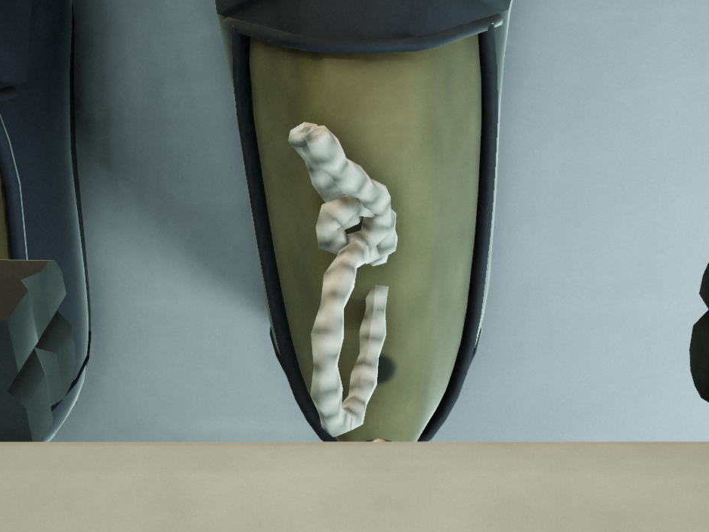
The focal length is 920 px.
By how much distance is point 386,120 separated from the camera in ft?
0.587

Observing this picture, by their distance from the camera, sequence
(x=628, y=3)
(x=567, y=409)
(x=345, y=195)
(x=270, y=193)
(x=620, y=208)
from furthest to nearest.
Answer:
1. (x=567, y=409)
2. (x=620, y=208)
3. (x=628, y=3)
4. (x=270, y=193)
5. (x=345, y=195)

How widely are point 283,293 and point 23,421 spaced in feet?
0.427

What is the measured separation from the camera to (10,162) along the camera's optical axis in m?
0.219

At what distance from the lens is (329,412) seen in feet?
0.540

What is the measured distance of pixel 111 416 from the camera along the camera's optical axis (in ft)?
0.995

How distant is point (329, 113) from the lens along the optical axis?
0.589 ft

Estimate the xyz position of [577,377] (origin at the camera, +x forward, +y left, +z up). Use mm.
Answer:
(296, -72, -36)

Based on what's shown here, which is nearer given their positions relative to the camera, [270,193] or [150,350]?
[270,193]

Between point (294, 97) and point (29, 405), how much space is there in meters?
0.103

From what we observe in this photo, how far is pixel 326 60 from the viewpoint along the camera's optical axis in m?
0.179

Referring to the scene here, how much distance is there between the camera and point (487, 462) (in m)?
0.060

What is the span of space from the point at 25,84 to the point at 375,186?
10.5 centimetres

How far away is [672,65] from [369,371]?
136 millimetres

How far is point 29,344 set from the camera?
101 mm

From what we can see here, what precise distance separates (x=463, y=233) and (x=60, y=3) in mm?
116

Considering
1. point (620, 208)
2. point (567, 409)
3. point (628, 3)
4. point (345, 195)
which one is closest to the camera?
point (345, 195)

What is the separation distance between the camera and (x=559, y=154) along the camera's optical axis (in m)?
0.268

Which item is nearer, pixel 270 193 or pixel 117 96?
pixel 270 193

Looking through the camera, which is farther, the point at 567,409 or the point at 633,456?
the point at 567,409

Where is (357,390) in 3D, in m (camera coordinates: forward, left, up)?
(0.185, -0.001, -0.025)

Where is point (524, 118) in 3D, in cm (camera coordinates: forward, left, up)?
(26.5, -4.9, 4.3)

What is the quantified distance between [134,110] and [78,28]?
0.088 feet
